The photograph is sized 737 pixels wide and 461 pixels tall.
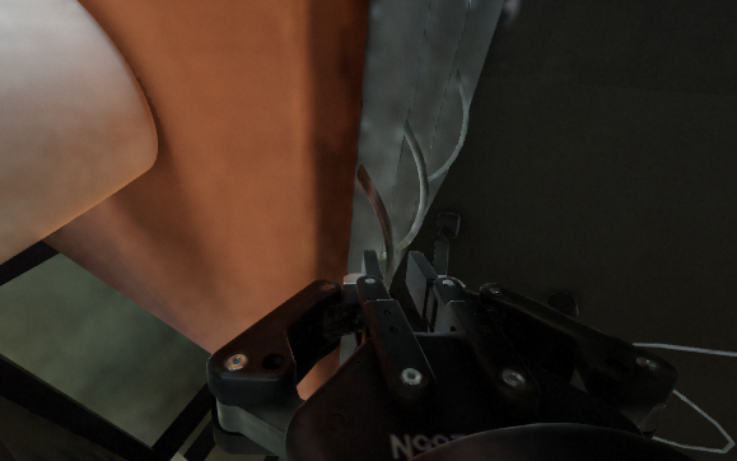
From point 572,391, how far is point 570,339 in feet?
0.082

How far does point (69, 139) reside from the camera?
3.14 inches

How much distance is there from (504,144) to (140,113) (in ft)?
2.067

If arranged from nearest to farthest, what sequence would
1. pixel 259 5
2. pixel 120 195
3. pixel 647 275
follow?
1. pixel 259 5
2. pixel 120 195
3. pixel 647 275

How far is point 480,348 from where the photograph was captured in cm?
8.5

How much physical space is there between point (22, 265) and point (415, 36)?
887mm

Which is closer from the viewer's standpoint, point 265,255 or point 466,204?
point 265,255

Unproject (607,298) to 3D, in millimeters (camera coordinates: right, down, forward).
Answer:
(550, 155, 718)

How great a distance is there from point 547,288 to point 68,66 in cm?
89.6

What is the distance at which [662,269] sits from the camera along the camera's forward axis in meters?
0.627

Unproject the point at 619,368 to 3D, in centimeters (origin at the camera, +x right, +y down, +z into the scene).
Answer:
(7.2, 4.0, 9.1)

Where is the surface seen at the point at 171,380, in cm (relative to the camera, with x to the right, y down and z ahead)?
(-89.5, 66.5, 127.2)

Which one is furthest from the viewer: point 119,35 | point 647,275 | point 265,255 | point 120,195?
point 647,275

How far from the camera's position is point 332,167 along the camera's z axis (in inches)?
4.09

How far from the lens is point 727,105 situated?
1.469 feet

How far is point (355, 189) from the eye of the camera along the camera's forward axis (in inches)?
5.58

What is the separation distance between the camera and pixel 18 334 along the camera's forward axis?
74.1 cm

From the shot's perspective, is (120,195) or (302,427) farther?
(120,195)

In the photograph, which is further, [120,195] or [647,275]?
[647,275]

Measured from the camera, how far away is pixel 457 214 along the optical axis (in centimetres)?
72.5

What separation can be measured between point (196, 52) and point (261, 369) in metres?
0.090

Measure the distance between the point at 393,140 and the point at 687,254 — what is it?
0.727m

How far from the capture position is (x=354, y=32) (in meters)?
0.084
